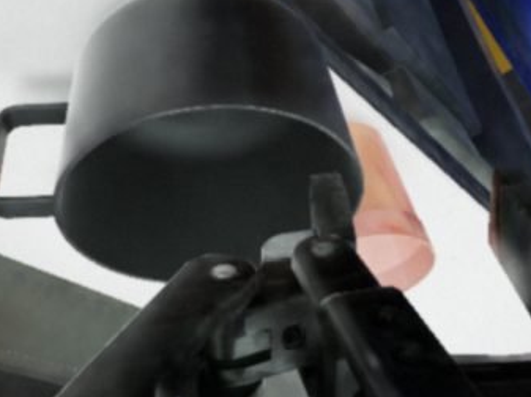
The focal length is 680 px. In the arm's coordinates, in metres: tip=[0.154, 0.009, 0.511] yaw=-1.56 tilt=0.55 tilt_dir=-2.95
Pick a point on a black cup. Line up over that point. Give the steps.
Black cup: pixel (230, 158)
Going straight down, the gripper lands: above the image
Gap right in the image ≈ -0.047 m
Gap up in the image ≈ -0.146 m
Image right, in the arm's axes = (cos(yaw), sin(yaw)) = (cos(-1.56), sin(-1.56)) = (0.011, -1.000)
Image up, in the arm's axes = (-sin(yaw), cos(yaw)) = (1.000, 0.011)
Move = gap right × image right + gap up × image up = -0.047 × (0.011, -1.000) + (-0.146) × (1.000, 0.011) = (-0.147, 0.045) m
Target = tip + move = (0.154, 0.009) + (-0.147, 0.045) = (0.007, 0.054) m
Length of the move = √((-0.147)² + 0.045²) = 0.154 m
Lined up before moving (within 0.02 m)? 0.154 ≥ 0.02, so no
